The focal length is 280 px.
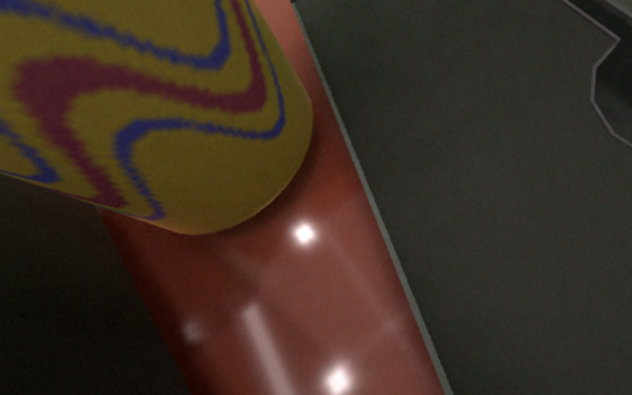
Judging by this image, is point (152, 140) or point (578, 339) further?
point (152, 140)

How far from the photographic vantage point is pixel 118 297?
7.9cm

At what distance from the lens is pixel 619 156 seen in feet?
0.108

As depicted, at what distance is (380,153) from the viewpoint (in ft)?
0.204

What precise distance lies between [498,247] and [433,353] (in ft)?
0.068

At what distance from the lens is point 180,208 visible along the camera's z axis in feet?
0.234

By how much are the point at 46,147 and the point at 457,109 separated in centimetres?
7.0

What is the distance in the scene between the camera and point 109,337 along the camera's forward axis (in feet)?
0.218

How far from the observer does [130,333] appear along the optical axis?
0.232 ft

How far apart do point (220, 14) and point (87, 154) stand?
0.108 ft

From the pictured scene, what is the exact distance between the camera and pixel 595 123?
3.5cm

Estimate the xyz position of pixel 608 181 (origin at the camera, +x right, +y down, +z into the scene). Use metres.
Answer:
(0.041, -0.002, 0.033)

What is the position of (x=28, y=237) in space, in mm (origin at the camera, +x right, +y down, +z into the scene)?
(-67, 9, 78)

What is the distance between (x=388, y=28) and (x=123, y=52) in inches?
2.25

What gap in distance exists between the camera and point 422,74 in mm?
58

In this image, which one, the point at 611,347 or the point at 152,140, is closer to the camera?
the point at 611,347

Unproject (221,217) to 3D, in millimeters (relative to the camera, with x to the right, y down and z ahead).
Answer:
(-23, 5, 79)

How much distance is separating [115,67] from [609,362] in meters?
0.077

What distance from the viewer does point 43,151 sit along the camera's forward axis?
1.96 inches
